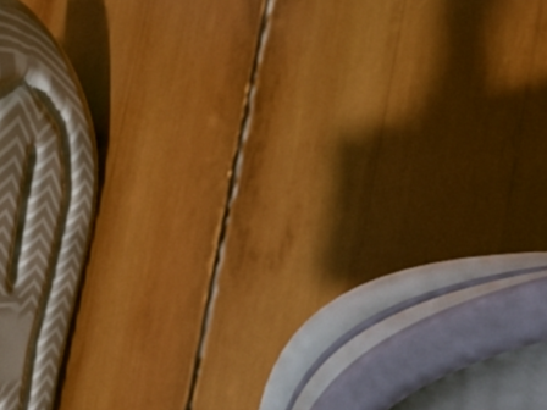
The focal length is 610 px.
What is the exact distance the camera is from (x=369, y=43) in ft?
1.00

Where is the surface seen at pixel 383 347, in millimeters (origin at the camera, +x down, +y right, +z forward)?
(21, 17, 90)

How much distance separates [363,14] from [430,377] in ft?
0.84

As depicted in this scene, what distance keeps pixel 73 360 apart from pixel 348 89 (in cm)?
19.6

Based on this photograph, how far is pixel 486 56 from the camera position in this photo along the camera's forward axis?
29.0 centimetres

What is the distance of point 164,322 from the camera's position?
12.10 inches

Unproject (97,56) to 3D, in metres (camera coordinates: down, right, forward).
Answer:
(-0.080, -0.096, 0.342)

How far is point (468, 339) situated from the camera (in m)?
0.08

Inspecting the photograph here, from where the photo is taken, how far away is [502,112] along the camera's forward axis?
0.932 ft

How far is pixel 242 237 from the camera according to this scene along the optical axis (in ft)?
1.00

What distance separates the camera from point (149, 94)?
0.33 m

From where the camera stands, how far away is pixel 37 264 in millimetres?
285

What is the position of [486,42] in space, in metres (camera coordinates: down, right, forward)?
(-0.077, 0.101, 0.291)

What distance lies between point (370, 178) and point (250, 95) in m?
0.08

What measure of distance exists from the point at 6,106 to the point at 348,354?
0.700 ft

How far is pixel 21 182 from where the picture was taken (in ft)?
0.89
